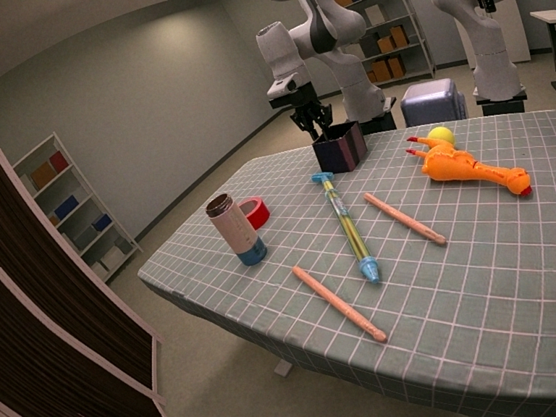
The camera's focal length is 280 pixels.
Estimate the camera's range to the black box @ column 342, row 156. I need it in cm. 70.9
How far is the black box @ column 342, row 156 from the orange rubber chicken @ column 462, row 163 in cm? 32.0
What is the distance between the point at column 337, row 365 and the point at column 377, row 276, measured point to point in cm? 14.2
